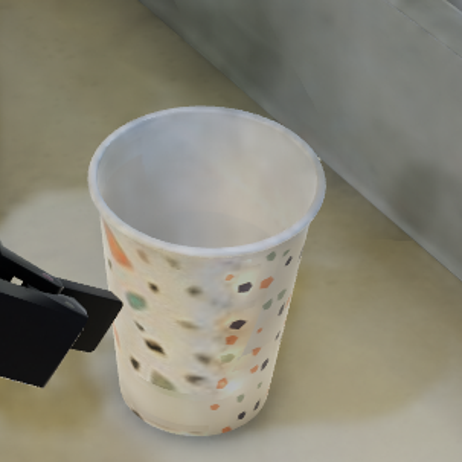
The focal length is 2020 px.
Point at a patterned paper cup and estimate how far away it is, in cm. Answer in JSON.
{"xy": [165, 214], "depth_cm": 80.3}
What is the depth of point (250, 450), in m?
0.797
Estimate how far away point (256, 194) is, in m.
0.790
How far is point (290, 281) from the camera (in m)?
0.756
